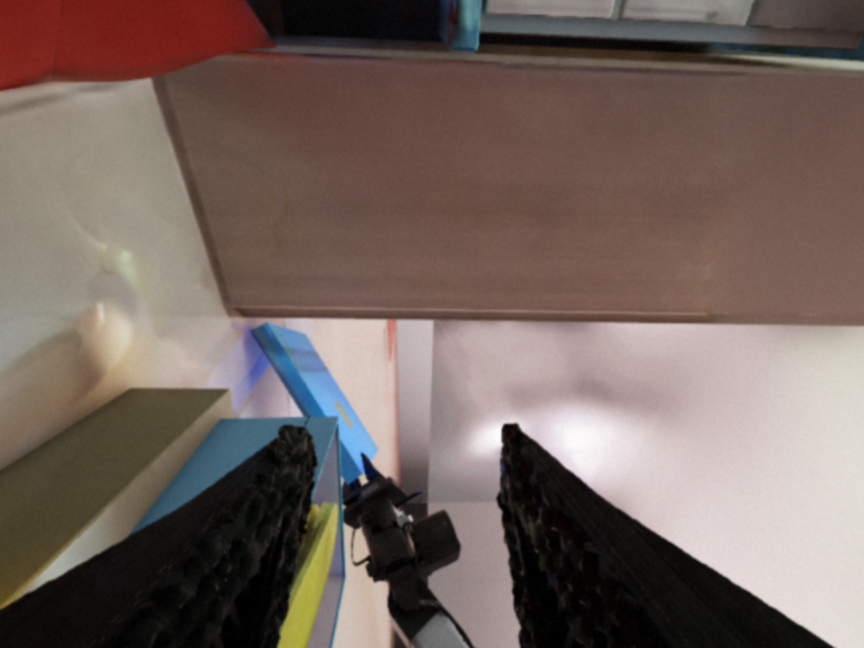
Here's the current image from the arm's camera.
How big is the sideways gap from the hand to the point at (130, 71), and which way? Reply in plain English.
9.4 in left to line up with the point at (130, 71).
How far in front of the end effector tip, along its axis, is the point at (130, 71)? Reply in plain English.
It's 14.1 in.
